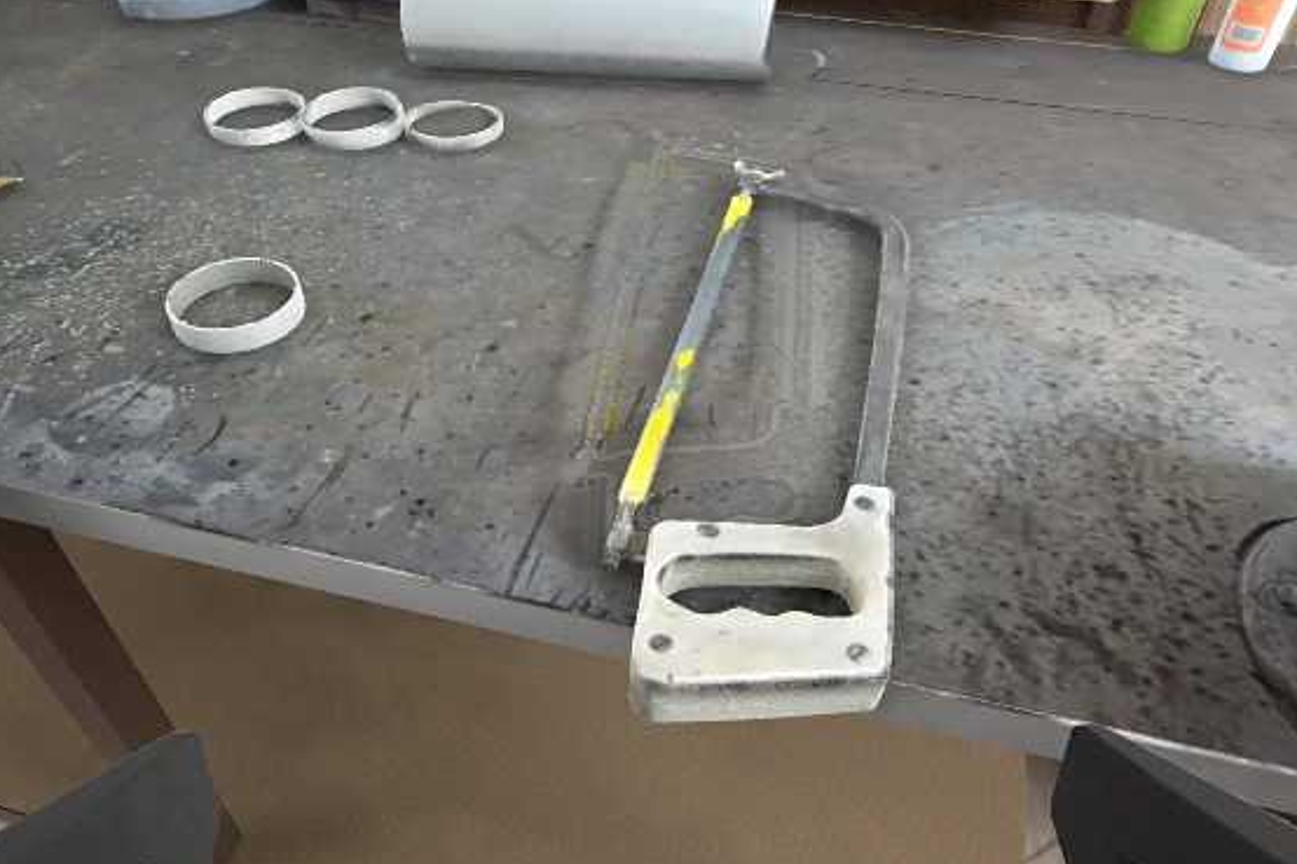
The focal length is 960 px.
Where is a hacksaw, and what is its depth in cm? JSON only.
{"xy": [680, 684], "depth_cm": 36.1}
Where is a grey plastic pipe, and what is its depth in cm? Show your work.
Position in the image: (593, 24)
Opposite edges: (400, 13), (772, 30)
Size in the image = √((772 - 400)² + (30 - 13)²) = 372 px
True size ≈ 29.6 cm
Depth = focal length · true size / size in the image = 960 · 29.6 / 372 = 76.4 cm
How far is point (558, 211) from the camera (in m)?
0.657
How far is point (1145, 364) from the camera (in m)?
0.542
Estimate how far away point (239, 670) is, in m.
1.166
